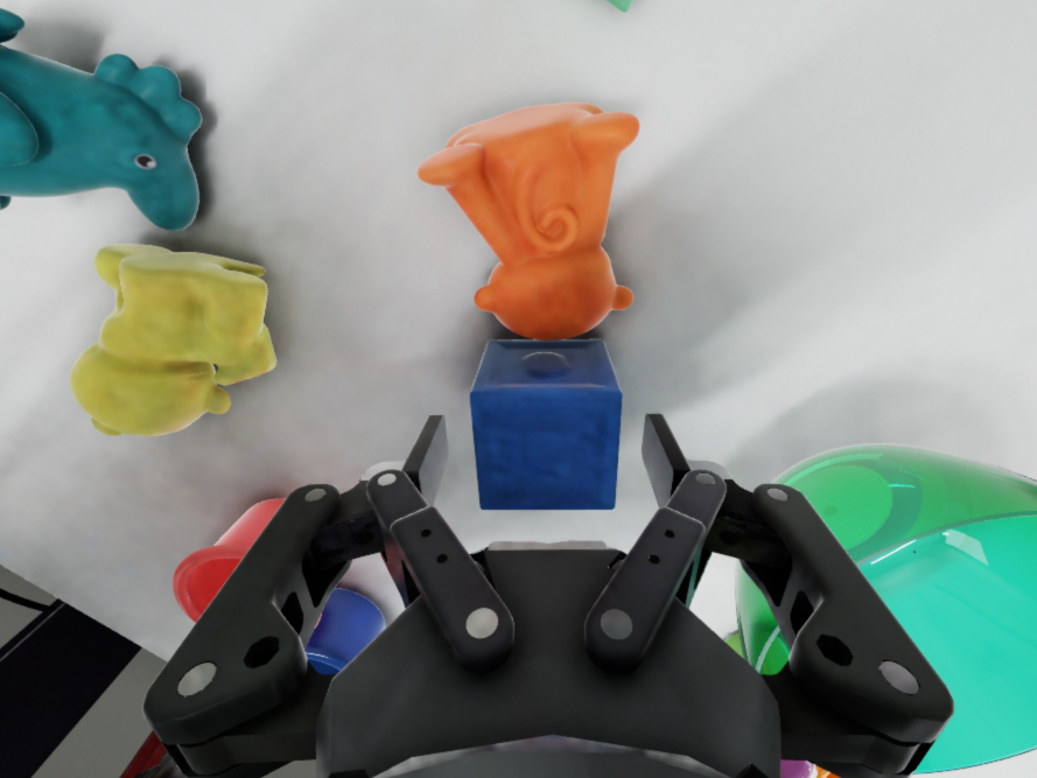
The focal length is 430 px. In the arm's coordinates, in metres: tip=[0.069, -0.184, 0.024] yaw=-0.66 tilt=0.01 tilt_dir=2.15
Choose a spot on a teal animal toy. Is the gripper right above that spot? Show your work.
Teal animal toy: pixel (144, 132)
Going straight down, the gripper lands at: (546, 388)
Gap right in the image ≈ -0.135 m
Gap up in the image ≈ 0.108 m
Image right, in the arm's axes = (cos(yaw), sin(yaw)) = (cos(-0.66), sin(-0.66)) = (0.790, -0.613)
Image up, in the arm's axes = (-sin(yaw), cos(yaw)) = (0.613, 0.790)
Move = gap right × image right + gap up × image up = -0.135 × (0.790, -0.613) + 0.108 × (0.613, 0.790) = (-0.040, 0.168) m
Target = tip + move = (0.069, -0.184) + (-0.040, 0.168) = (0.029, -0.016) m
Distance to move = √((-0.040)² + 0.168²) = 0.173 m
Lined up (within 0.02 m)? 0.173 ≥ 0.02, so no
